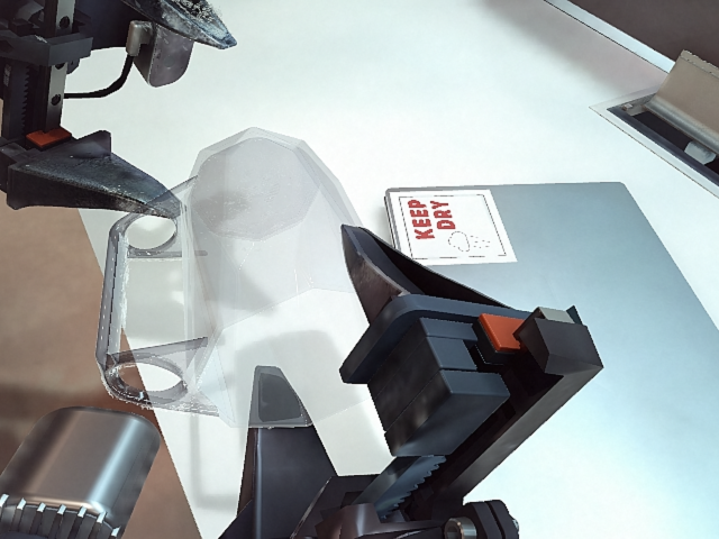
excess range of the spot at column 675, row 157 relative to the clear container at column 267, row 267:
0.431 m.
closer one (the spot at column 114, row 462, the spot at column 572, row 113):
The spot at column 114, row 462.
the spot at column 197, row 420 z-depth:
0.383 m.
camera depth of the spot at column 53, row 87:
0.279 m.
direct distance the spot at column 197, row 420–the clear container at column 267, row 267:
0.236 m.
